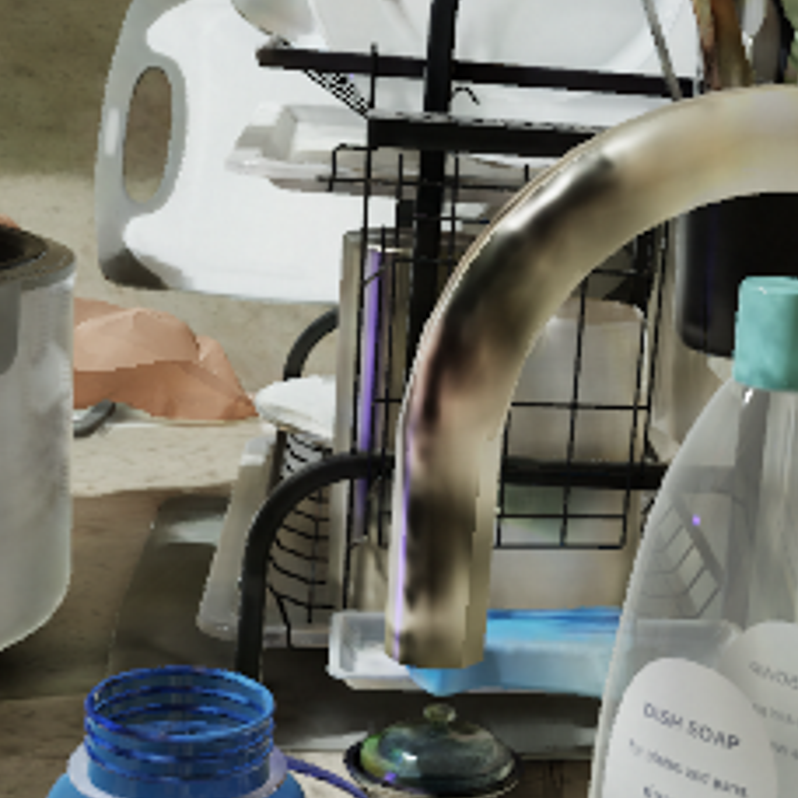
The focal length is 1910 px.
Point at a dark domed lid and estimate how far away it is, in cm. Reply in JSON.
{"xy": [379, 761], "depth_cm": 88.5}
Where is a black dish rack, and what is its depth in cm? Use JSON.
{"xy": [264, 554], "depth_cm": 90.4}
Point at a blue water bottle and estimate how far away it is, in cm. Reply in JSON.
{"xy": [190, 768], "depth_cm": 62.2}
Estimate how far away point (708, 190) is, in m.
0.45
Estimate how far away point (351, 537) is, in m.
0.93
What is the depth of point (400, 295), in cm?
90.0
